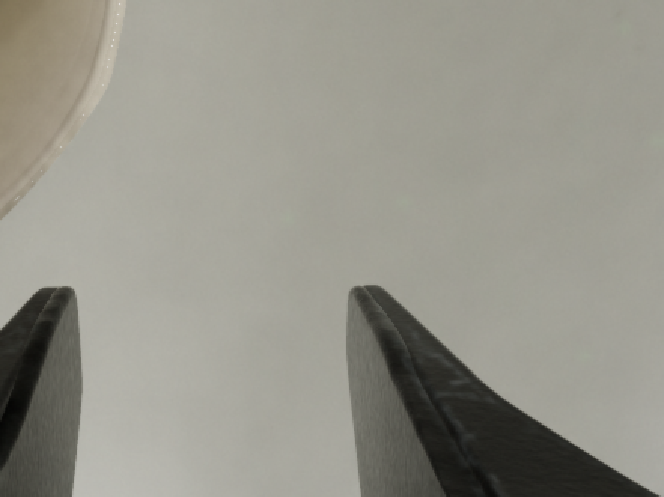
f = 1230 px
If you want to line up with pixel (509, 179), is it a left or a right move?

Right

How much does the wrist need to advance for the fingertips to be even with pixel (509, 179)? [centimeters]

About 9.4 cm

